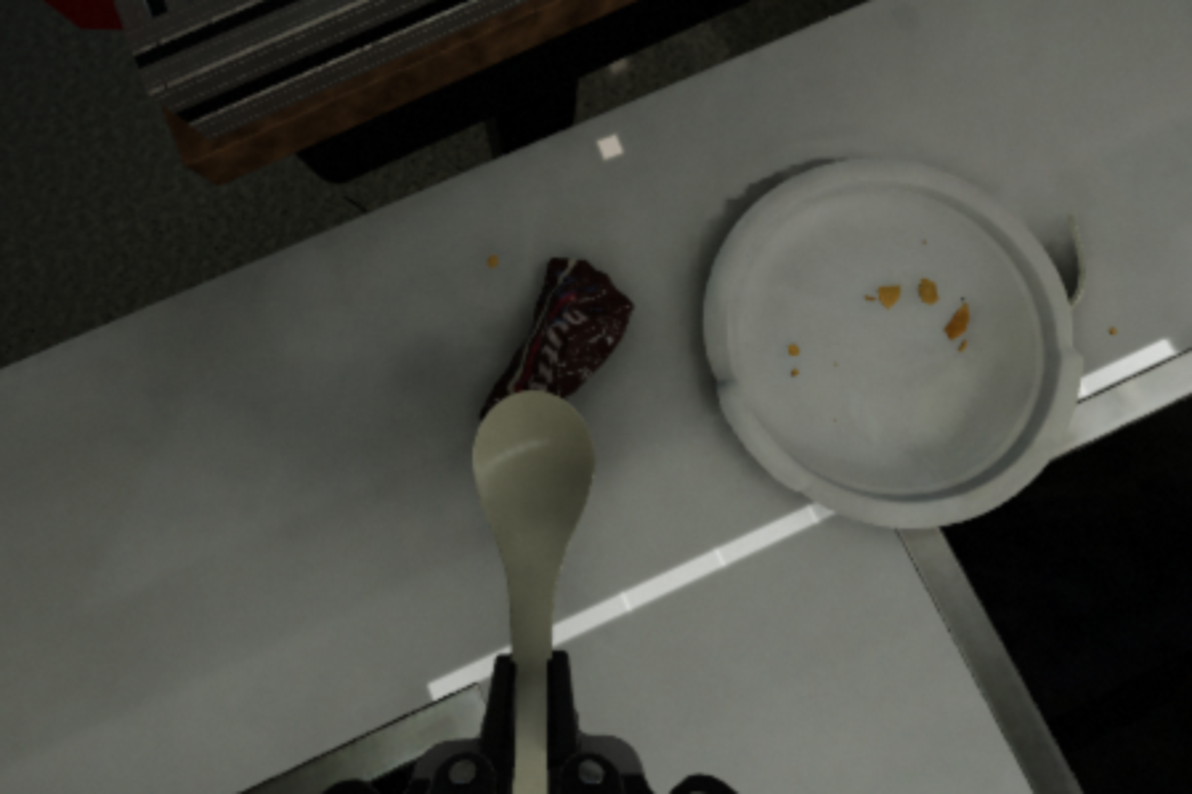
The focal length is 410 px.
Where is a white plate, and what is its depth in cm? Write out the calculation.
Pixel: (821, 354)
Opposite edges: (846, 162), (936, 525)
Span in the image = √((936 − 846)² + (525 − 162)²) = 374 px
Physical span ≈ 14.9 cm
Depth = focal length × physical span ÷ span in the image = 410 × 14.9 ÷ 374 = 16.3 cm
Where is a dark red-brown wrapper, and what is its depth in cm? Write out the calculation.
Pixel: (572, 301)
Opposite edges: (525, 337), (597, 370)
Span in the image = √((597 − 525)² + (370 − 337)²) = 79 px
Physical span ≈ 3.3 cm
Depth = focal length × physical span ÷ span in the image = 410 × 3.3 ÷ 79 = 17.1 cm
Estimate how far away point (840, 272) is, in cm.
18.3
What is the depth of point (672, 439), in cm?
17.7
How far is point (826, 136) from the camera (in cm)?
19.2
